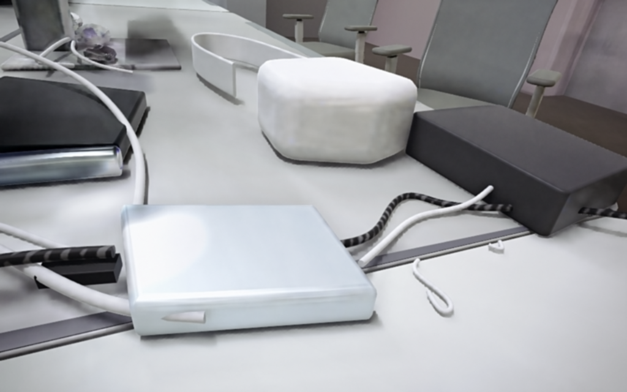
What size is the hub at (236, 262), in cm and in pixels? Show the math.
Physical size ≈ 10.3 cm
Opposite edges: (125, 270), (350, 254)
Size in the image = sqrt((350 - 125)^2 + (270 - 254)^2) = 226 px
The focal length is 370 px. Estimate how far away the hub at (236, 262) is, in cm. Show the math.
Depth = focal length * physical size / size in the image = 370 * 10.3 / 226 = 16.9 cm
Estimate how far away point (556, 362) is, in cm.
16.3
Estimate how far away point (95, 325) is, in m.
0.159
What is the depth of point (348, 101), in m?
0.288
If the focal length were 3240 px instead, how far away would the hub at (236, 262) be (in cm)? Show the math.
Depth = focal length * physical size / size in the image = 3240 * 10.3 / 226 = 147.7 cm
